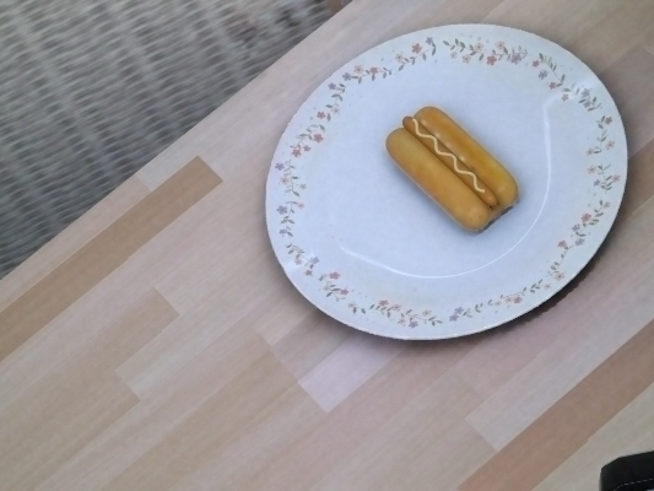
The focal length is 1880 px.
### From where this photo was taken, how far away is the spot at [565, 210]?
approx. 1.26 metres

### Distance of the spot at [327, 170] relative to the toy hot dog seen at [465, 172]?
approx. 0.11 metres

### Depth to the toy hot dog seen at [465, 172], please.
approx. 1.27 metres

### The spot at [399, 177] is less than 0.9 metres from camera, true? True or false?
false

### I want to know how far the spot at [399, 177] is from the spot at [277, 233].
approx. 0.10 metres

### How far off is the spot at [535, 58] from whoever took this picture?
approx. 1.32 metres

### Has the spot at [277, 233] got more than 2 metres of space between it and the camera? True or false?
false

### Range to the spot at [327, 170]?
approx. 1.33 metres

